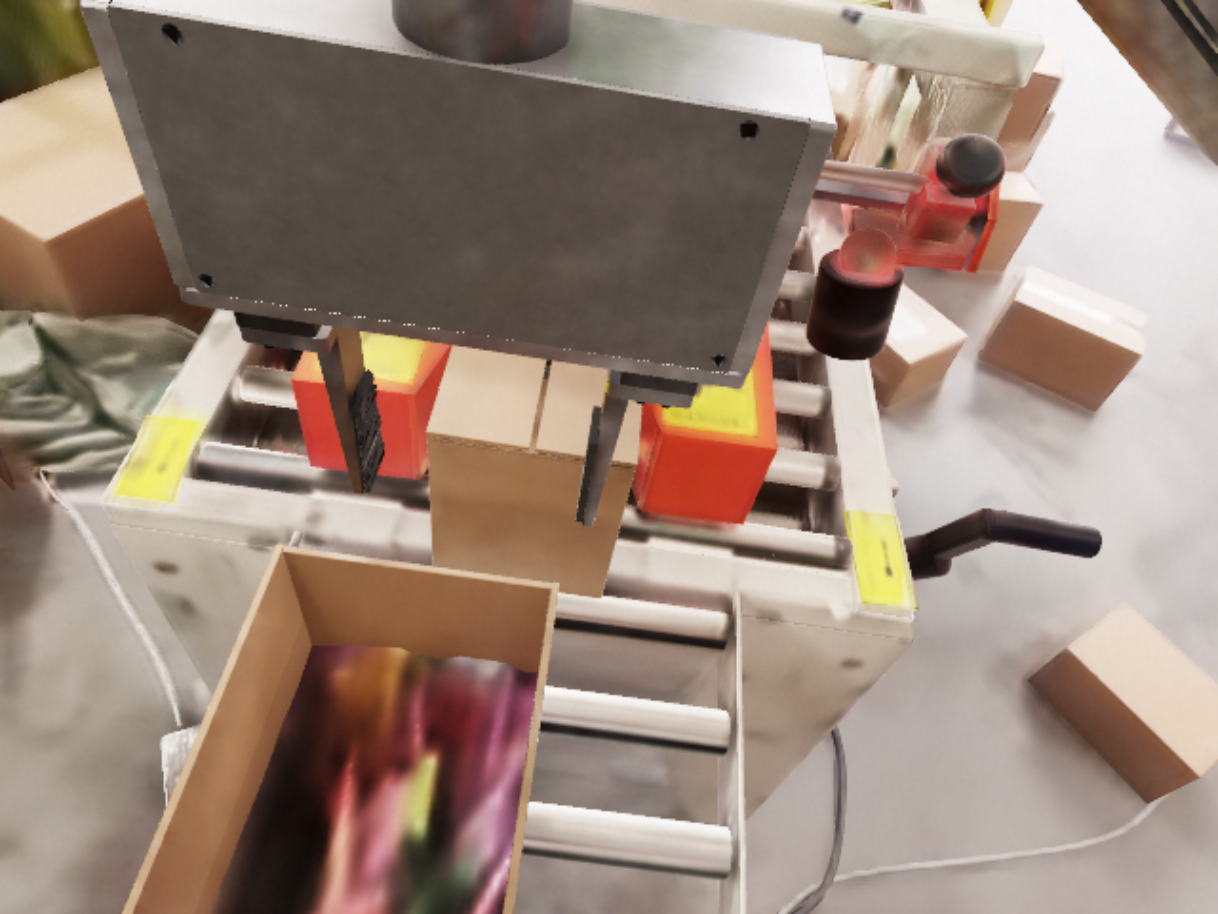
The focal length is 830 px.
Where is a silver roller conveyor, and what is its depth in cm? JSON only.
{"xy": [684, 855], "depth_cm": 43.2}
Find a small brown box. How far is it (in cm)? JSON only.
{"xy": [1110, 695], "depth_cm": 106.1}
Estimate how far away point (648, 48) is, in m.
0.194
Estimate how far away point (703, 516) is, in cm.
55.2
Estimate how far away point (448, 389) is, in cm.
43.0
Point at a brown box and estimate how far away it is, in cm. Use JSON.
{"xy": [1089, 362], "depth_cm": 149.9}
